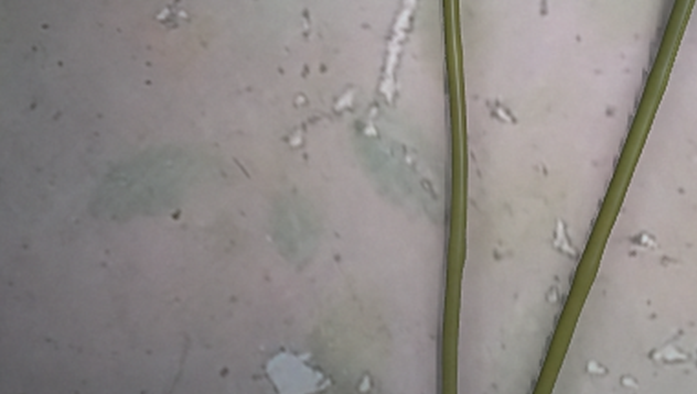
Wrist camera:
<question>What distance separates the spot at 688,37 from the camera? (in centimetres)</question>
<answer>Around 12.5 cm</answer>
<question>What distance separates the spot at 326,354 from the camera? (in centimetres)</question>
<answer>Around 15.6 cm</answer>
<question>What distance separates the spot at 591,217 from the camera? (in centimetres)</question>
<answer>Around 13.6 cm</answer>
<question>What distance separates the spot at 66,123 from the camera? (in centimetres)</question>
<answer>Around 16.5 cm</answer>
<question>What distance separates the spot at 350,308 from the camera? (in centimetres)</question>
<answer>Around 15.3 cm</answer>
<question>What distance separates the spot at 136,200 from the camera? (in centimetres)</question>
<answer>Around 16.3 cm</answer>
